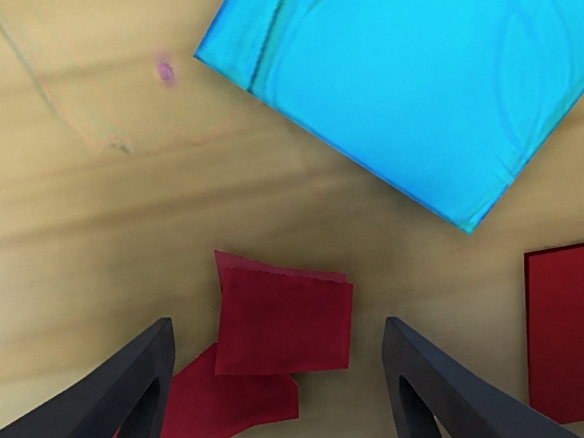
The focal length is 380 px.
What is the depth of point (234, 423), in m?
0.125
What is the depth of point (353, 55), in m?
0.097
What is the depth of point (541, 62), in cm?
9.8
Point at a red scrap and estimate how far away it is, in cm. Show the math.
Location: (273, 343)
Endpoints: (220, 320), (350, 333)
Size in the image = √((350 − 220)² + (333 − 320)²) = 131 px
Actual size ≈ 4.0 cm
Distance = focal length × actual size / size in the image = 380 × 4.0 / 131 = 11.6 cm
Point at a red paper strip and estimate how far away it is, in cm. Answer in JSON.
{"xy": [570, 343], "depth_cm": 12.2}
